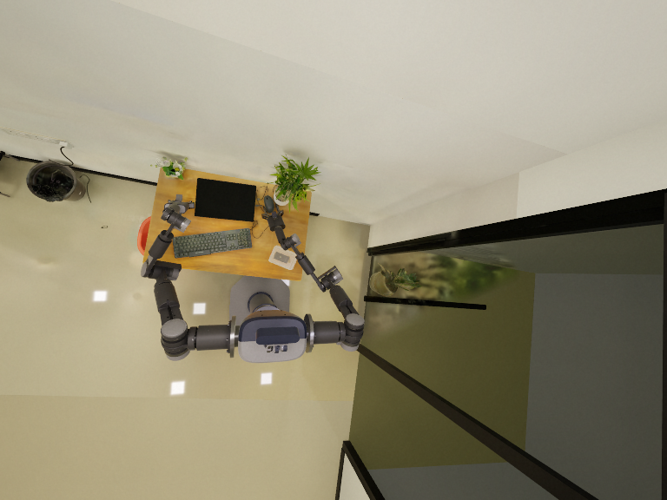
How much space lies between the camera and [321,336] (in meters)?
1.29

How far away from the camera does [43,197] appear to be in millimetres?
1866

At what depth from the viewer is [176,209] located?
4.130 feet

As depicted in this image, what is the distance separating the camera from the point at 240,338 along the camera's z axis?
114.5 centimetres

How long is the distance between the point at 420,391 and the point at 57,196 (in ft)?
8.62

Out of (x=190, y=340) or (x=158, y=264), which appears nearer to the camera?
(x=190, y=340)

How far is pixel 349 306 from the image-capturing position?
1.45 metres

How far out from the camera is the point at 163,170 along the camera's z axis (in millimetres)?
1583

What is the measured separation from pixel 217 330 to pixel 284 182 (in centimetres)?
77.8

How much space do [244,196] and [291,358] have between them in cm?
102.3

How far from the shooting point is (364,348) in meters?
2.49

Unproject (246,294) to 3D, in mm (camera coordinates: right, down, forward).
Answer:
(-732, 375, 2385)

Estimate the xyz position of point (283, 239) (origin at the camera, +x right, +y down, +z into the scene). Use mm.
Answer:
(-285, -62, 1621)

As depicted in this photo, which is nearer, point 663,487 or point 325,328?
point 663,487

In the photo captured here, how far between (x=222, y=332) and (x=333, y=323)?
48.9cm

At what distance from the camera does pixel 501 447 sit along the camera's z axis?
113.9 cm

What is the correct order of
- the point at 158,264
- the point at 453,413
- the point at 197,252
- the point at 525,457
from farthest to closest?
the point at 197,252 → the point at 453,413 → the point at 158,264 → the point at 525,457
